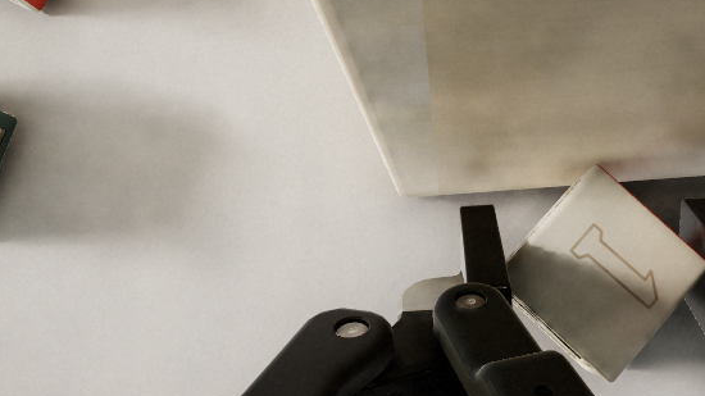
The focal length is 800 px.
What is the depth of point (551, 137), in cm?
13.0
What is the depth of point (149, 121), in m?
0.189
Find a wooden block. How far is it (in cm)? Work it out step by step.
Pixel: (577, 258)
Opposite edges: (540, 220), (660, 327)
Span in the image = sqrt((660 - 540)**2 + (327 - 220)**2) = 161 px
Physical span ~ 3.0 cm
Distance = focal length * physical span / span in the image = 800 * 3.0 / 161 = 14.9 cm
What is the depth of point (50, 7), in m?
0.193
